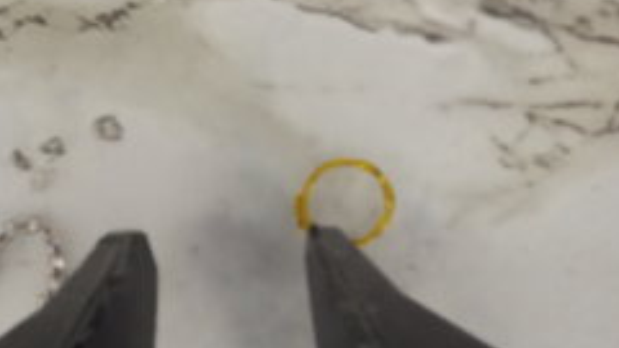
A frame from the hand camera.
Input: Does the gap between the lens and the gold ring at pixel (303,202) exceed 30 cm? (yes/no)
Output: No
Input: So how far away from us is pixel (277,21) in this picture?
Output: 16.7 cm
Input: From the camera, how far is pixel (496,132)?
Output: 17.6 cm
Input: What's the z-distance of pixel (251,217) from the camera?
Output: 17.7 cm
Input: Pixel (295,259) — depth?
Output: 18.0 cm
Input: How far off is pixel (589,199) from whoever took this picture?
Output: 18.2 cm
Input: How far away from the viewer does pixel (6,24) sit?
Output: 16.2 cm
